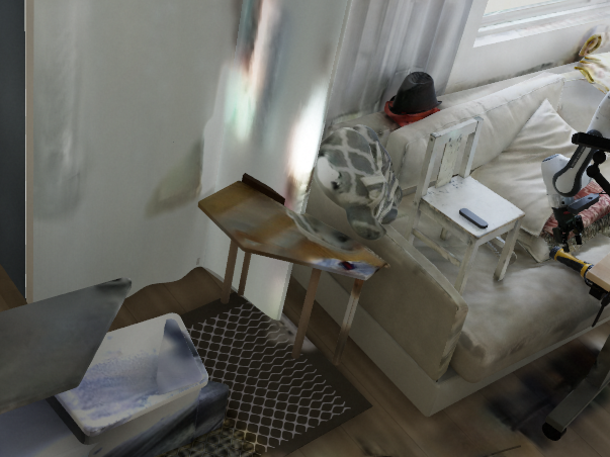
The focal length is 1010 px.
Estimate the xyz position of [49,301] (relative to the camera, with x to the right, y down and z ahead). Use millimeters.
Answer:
(-768, 220, 3017)

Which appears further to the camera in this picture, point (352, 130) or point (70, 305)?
point (352, 130)

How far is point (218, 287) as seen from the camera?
3.98 m

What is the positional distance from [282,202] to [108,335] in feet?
2.52

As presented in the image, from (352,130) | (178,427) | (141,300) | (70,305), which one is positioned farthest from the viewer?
(141,300)

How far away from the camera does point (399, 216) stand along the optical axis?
3.93 meters

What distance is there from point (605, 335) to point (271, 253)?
5.255 feet

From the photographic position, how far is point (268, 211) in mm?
3524

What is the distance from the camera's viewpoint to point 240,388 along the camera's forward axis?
3.61 meters

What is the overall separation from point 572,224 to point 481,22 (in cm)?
97.5

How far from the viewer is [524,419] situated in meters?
3.75

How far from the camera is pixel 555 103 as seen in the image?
13.604 feet

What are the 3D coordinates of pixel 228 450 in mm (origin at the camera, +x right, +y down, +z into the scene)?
(-258, 745, 3398)

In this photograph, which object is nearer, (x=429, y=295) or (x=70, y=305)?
(x=70, y=305)

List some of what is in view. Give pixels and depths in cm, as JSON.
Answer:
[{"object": "white small chair", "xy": [460, 188], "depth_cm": 362.5}, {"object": "black hat", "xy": [418, 86], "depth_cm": 372.0}]

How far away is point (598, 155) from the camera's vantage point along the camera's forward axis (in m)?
2.82

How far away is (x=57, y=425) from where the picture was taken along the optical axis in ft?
10.21

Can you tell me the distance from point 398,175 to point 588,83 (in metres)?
1.13
